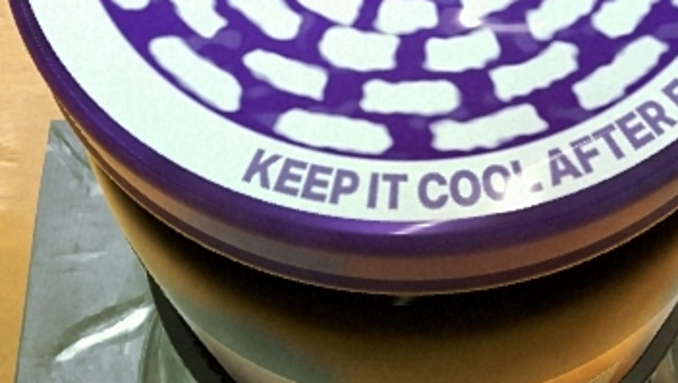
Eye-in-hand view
is the surface at (x=49, y=76) more distant from the lens than the surface at (x=22, y=258)
Answer:
nope
Let me know the depth of the surface at (x=619, y=223). Use a full sentence.
Answer:
The z-distance from the camera to the surface at (x=619, y=223) is 71 mm.
Please tell me the depth of the surface at (x=333, y=236) as seen from the camera. Use a full sentence.
Answer:
In camera coordinates, the surface at (x=333, y=236) has a depth of 68 mm.
Please tell me the depth of the surface at (x=288, y=147) as seen from the camera. Use a full sentence.
Answer:
As far as I can tell, the surface at (x=288, y=147) is 70 mm from the camera.
distance from camera to the surface at (x=207, y=267)? Use a full sentence.
Answer:
In camera coordinates, the surface at (x=207, y=267) has a depth of 87 mm.
The surface at (x=323, y=235) — depth? Use a full sentence.
Answer:
The surface at (x=323, y=235) sits 68 mm from the camera.
